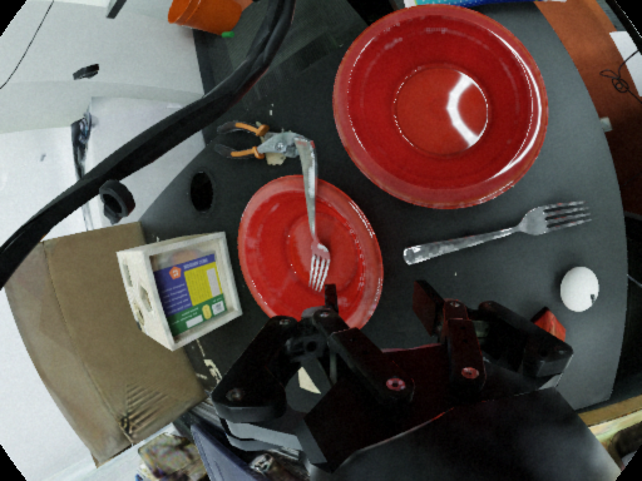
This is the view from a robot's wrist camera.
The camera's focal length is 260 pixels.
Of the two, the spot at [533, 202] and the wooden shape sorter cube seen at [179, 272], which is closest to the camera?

The spot at [533, 202].

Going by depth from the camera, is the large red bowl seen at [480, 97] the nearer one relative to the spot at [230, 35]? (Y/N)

Y.

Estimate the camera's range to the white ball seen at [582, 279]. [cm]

Roughly 13.8 centimetres.

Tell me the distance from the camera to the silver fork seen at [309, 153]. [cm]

Roughly 20.0 centimetres.

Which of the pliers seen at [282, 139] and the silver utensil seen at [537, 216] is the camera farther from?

The pliers.

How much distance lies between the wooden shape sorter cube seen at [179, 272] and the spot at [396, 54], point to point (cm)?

Roughly 36.2 centimetres.

